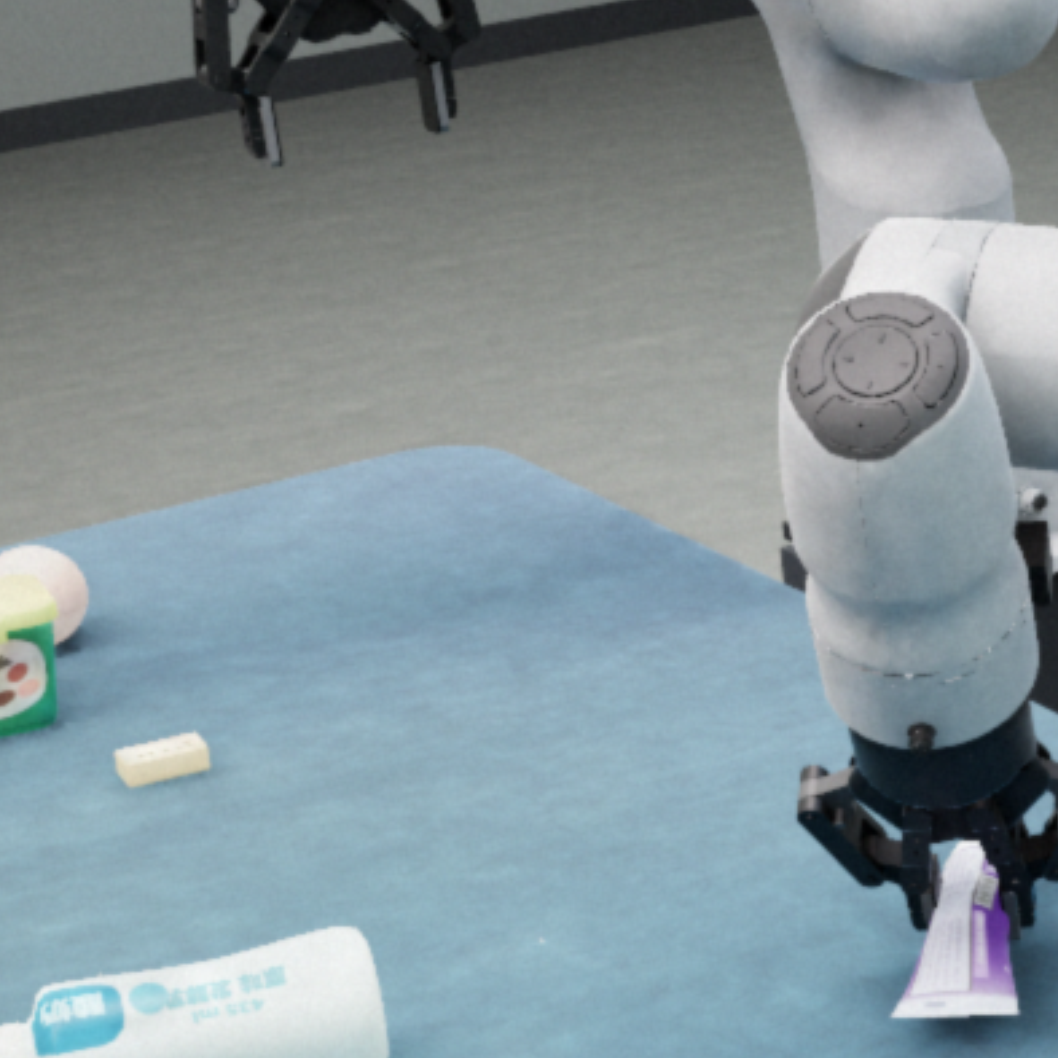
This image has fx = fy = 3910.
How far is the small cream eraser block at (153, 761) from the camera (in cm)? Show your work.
Actual size ~ 4.7 cm
Edge pixels: (118, 770), (209, 749)
Size in the image = sqrt((209 - 118)**2 + (770 - 749)**2) = 93 px
Distance from the camera = focal length * actual size / size in the image = 3910 * 4.7 / 93 = 197.6 cm
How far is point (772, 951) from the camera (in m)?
1.724
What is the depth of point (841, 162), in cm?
215.5
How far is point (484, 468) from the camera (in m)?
2.491
